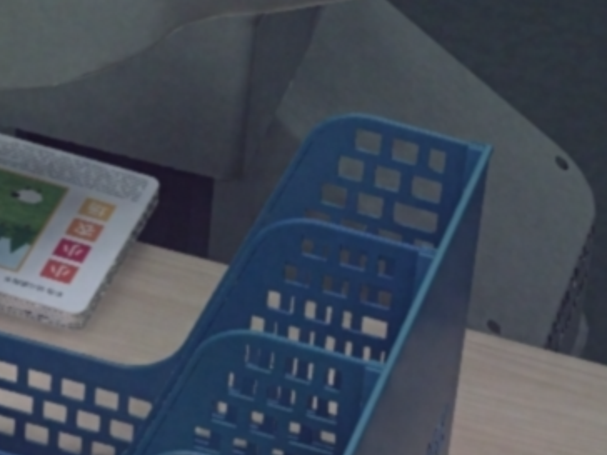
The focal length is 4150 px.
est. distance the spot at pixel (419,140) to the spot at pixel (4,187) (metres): 0.42
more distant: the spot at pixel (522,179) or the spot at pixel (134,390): spot at pixel (522,179)
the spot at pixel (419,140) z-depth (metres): 1.89
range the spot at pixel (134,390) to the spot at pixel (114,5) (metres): 0.20
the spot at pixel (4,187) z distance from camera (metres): 2.25
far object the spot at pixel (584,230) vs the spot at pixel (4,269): spot at pixel (584,230)
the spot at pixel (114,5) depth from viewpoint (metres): 1.97
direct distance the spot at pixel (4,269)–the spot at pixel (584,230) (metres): 0.64
